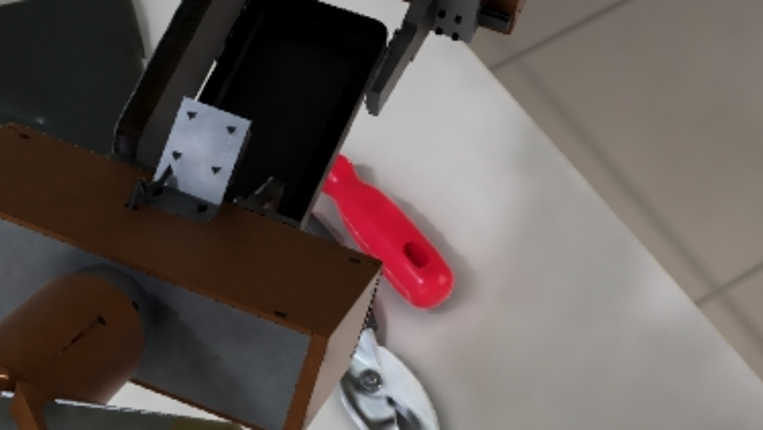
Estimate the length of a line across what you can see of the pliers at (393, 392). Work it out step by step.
Physical size ≈ 4.2 cm
Endpoints: (353, 419), (416, 377)
Size in pixels = sqrt((416 - 353)^2 + (419 - 377)^2) = 76 px
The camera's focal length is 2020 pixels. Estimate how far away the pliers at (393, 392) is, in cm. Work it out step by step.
Depth = focal length * physical size / size in pixels = 2020 * 4.2 / 76 = 111.6 cm
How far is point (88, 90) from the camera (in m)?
1.13
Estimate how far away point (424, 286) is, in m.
1.07
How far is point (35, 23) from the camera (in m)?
1.16
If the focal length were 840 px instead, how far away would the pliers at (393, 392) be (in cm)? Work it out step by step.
Depth = focal length * physical size / size in pixels = 840 * 4.2 / 76 = 46.4 cm
